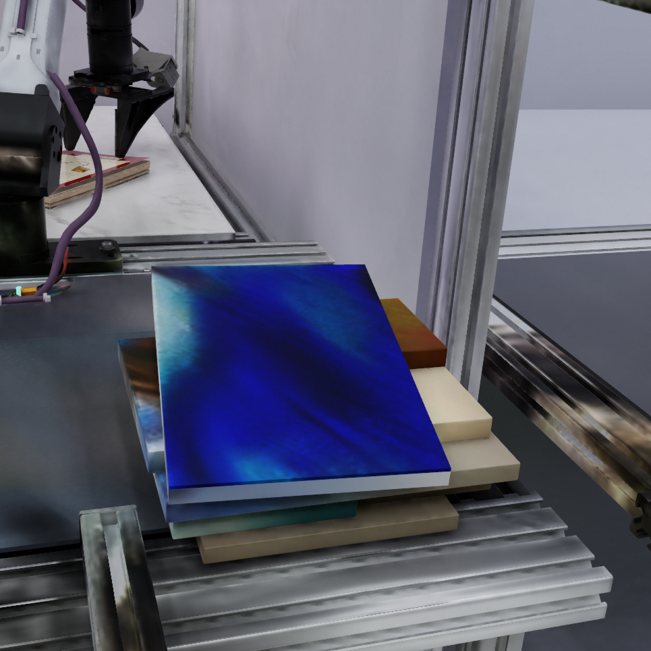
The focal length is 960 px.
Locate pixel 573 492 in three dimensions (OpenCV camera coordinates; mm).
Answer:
(527, 355, 2036)

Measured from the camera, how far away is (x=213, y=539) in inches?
20.35

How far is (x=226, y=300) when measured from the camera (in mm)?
621

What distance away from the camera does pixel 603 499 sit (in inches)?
79.41

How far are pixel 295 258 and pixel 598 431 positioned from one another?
0.399 m

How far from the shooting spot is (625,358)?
808 millimetres

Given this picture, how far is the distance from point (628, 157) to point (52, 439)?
3.860 feet

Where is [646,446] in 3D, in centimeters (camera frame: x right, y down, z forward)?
(22.7, 8.5, 67.6)

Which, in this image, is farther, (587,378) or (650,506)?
(587,378)

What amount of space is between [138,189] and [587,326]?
23.63 inches

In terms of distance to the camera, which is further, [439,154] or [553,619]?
[439,154]

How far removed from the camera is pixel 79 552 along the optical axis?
52.1cm

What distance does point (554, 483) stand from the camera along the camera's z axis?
81.22 inches

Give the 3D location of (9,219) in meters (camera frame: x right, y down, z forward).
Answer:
(-0.289, -0.097, 0.875)

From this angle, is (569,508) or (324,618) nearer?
(324,618)

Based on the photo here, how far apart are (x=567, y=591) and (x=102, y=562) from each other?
251mm

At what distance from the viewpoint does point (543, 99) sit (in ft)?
6.234

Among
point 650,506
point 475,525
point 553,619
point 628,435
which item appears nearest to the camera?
point 553,619

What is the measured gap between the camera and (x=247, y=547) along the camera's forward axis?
51.7cm

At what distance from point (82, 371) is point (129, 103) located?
0.589 m

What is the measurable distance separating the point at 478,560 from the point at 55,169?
56.7cm

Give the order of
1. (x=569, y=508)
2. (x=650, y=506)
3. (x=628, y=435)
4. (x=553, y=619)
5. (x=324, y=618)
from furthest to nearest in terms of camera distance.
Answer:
1. (x=569, y=508)
2. (x=628, y=435)
3. (x=650, y=506)
4. (x=553, y=619)
5. (x=324, y=618)

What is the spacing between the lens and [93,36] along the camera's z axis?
1.225m
